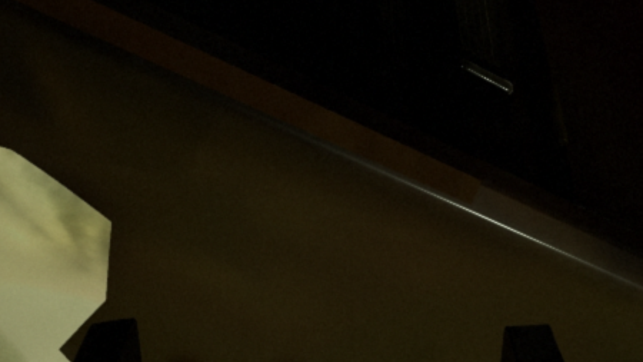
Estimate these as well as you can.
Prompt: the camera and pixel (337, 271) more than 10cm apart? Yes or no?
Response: Yes.

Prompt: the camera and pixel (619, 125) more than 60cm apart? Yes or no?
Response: No.

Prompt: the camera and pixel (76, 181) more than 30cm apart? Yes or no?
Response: No.

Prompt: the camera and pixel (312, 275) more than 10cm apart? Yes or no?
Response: Yes.

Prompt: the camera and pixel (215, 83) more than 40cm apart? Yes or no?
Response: No.

